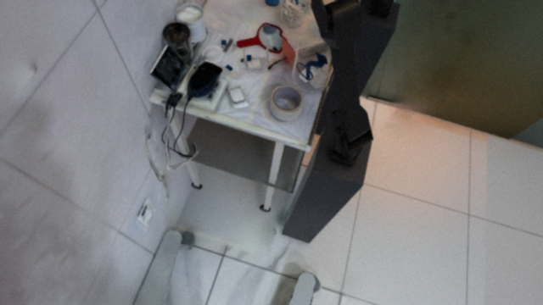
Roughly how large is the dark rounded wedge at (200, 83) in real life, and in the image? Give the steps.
Physical size ≈ 12.3 cm
Opposite edges: (191, 99), (213, 63)
Size in the image = √((213 − 191)² + (99 − 63)²) = 42 px
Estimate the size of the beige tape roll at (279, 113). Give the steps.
Physical size ≈ 10.3 cm
Opposite edges: (287, 84), (287, 121)
Size in the image = 121 − 84 = 37 px
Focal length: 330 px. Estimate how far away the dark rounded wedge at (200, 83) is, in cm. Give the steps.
Distance = focal length × physical size ÷ size in the image = 330 × 12.3 ÷ 42 = 96.6 cm
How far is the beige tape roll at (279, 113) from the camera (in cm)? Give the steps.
Distance = focal length × physical size ÷ size in the image = 330 × 10.3 ÷ 37 = 91.9 cm
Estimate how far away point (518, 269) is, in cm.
159.9
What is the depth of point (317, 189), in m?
0.972
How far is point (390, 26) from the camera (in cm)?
112.8
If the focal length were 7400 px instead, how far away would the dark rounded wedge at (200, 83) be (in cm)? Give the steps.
Distance = focal length × physical size ÷ size in the image = 7400 × 12.3 ÷ 42 = 2167.1 cm
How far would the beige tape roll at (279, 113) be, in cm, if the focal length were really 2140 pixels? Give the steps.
Distance = focal length × physical size ÷ size in the image = 2140 × 10.3 ÷ 37 = 595.7 cm
